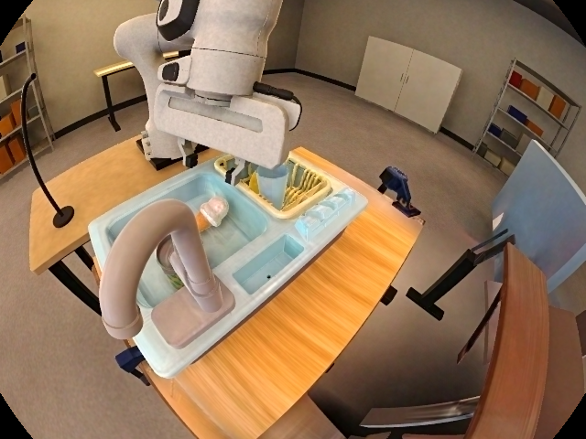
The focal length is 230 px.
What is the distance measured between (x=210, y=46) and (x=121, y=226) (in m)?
0.291

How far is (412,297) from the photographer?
1100mm

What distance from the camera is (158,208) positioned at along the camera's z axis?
10.2 centimetres

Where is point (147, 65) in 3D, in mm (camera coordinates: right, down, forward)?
(-327, -348, 376)

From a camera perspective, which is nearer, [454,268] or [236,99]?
[236,99]

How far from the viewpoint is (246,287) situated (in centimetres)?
28.8

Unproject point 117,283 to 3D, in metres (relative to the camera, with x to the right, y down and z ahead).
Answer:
(-0.073, 0.026, 0.076)

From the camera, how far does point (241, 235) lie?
0.368 metres

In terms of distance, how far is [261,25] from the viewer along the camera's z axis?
0.179 m

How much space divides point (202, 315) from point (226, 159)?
0.945 feet

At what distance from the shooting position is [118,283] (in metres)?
0.076

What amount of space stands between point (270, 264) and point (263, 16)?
30.2 centimetres

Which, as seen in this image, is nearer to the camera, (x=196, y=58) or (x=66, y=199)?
(x=196, y=58)

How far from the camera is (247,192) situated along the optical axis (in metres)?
0.348

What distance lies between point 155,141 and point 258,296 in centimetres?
51.5

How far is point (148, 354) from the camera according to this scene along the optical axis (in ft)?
0.576

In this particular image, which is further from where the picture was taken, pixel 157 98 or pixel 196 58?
pixel 157 98
